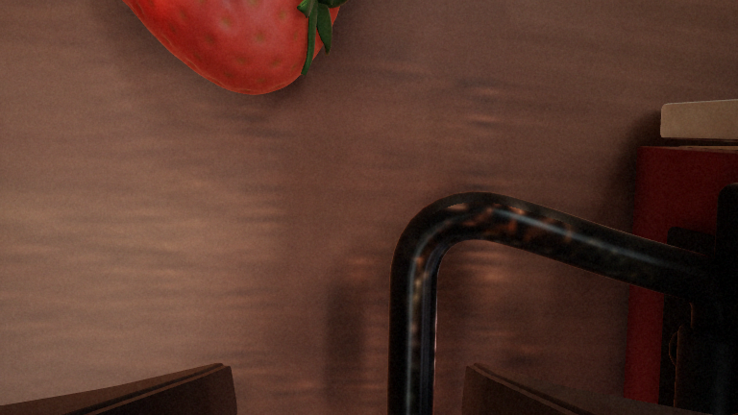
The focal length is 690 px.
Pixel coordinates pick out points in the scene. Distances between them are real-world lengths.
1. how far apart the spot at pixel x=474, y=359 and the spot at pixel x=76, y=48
Around 4.2 inches.
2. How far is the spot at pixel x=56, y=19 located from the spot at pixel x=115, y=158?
Around 1.1 inches.
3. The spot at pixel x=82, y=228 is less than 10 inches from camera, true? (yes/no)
Yes.
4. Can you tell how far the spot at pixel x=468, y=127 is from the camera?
Around 5.9 inches.
